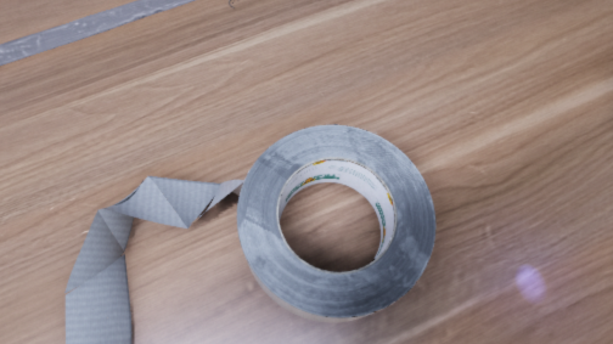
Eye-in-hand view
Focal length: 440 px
Prompt: Depth reading at the grey duct tape at (283, 172)? (in inches) Roughly is fine. Leave out the unit.
Response: 12

Prompt: What's the range from the camera to the spot at (326, 337)? (in inches) Roughly is fine. Leave out the unit.
Response: 12

Prompt: Give me the range from the camera to the spot at (133, 176). (in inches) Roughly is fine. Leave out the unit.
Response: 14

Prompt: Depth to the spot at (538, 223), please. (in inches) Roughly is fine. Leave out the unit.
Response: 14

Prompt: By how much does the camera's distance to the spot at (605, 65) exceed its distance to the spot at (270, 330)? (in inches) Roughly is fine. Leave out the unit.
Response: 4

Prompt: How far is the spot at (127, 54) from me, looking through this camera? (in inches) Roughly is fine. Leave out the unit.
Response: 16

Prompt: Estimate the camera's range to the spot at (464, 196). (in inches) Roughly is fine. Leave out the unit.
Response: 14

Prompt: How far is the spot at (464, 196) from the grey duct tape at (283, 172)? (in inches) Roughly is fine. Leave out the unit.
Response: 6

